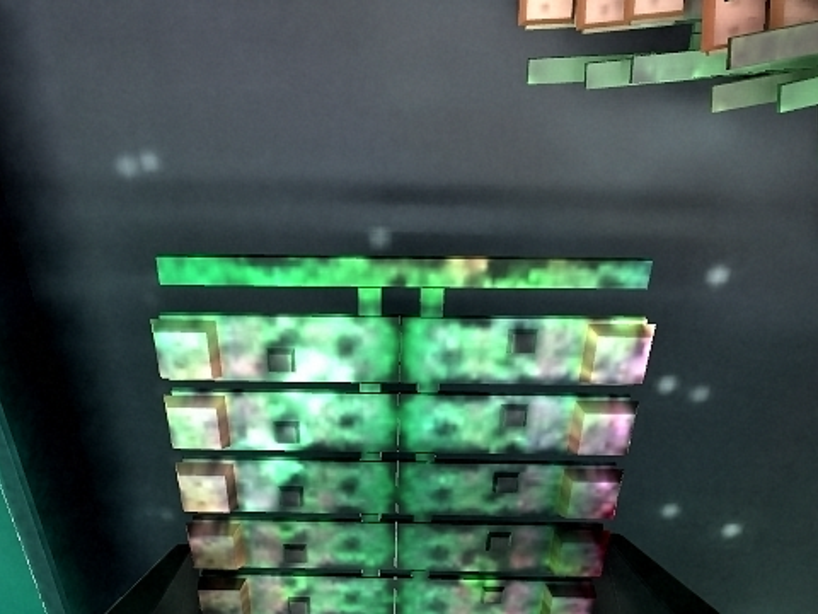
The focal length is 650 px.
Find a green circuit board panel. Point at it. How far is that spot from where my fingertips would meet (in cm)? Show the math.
Where the fingertips would meet: at (395, 567), depth ≈ 10.7 cm
Green circuit board panel: at (184, 355), depth ≈ 8.6 cm
Ahead = object depth - fingertip depth = 8.6 - 10.7 = -2.1 cm
Right of the fingertips ≈ -2.9 cm
Down from the fingertips ≈ -3.6 cm
Distance = √(ahead² + right² + down²) = √((-2.1)² + (-2.9)² + (-3.6)²) = 5.1 cm
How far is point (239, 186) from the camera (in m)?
0.116
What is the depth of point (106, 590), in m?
0.156
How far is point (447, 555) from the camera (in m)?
0.103
